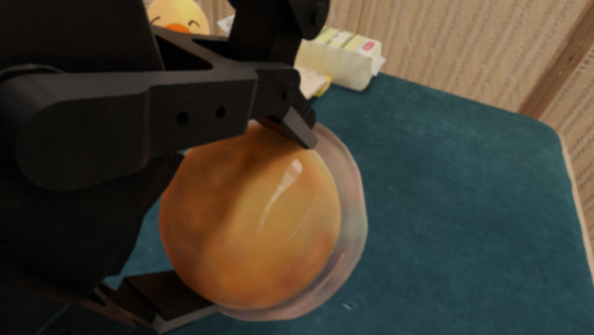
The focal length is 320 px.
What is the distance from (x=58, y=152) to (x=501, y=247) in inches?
16.90

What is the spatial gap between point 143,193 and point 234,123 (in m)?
0.023

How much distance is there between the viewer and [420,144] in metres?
0.528

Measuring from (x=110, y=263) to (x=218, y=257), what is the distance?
42mm

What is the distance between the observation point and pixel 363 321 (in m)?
0.264

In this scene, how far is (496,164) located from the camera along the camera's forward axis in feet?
1.665

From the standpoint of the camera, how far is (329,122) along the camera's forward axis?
549mm

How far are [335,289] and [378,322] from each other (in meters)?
0.180

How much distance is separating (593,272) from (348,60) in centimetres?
49.0

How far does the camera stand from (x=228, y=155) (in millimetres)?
112

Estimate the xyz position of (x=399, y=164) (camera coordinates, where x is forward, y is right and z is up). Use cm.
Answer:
(47.3, 15.1, -0.3)

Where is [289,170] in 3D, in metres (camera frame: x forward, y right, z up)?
(0.109, -0.002, -0.002)

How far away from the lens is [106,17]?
1.76 inches

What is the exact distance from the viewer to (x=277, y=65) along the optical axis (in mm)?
84

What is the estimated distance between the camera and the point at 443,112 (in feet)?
2.092

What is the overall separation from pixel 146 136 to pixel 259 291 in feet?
0.241

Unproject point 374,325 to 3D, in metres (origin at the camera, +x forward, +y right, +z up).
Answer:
(0.262, 0.068, -0.141)

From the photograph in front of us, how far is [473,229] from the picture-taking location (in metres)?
0.379
